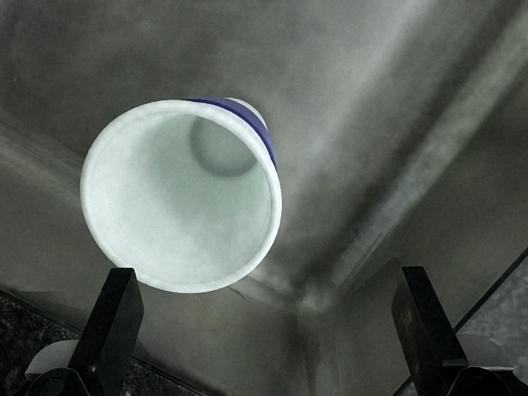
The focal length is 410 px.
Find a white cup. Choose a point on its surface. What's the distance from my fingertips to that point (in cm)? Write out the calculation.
Where the fingertips would meet: pixel (269, 264), depth ~ 15.0 cm
White cup: pixel (163, 208), depth ~ 25.2 cm
Ahead = object depth - fingertip depth = 25.2 - 15.0 = 10.2 cm
Right of the fingertips ~ -6.3 cm
Down from the fingertips ~ -1.8 cm
Straight-line distance = sqrt(ahead**2 + right**2 + down**2) = sqrt(10.2**2 + (-6.3)**2 + (-1.8)**2) = 12.1 cm
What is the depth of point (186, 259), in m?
0.22
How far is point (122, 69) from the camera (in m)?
0.33
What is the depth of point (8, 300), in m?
0.23
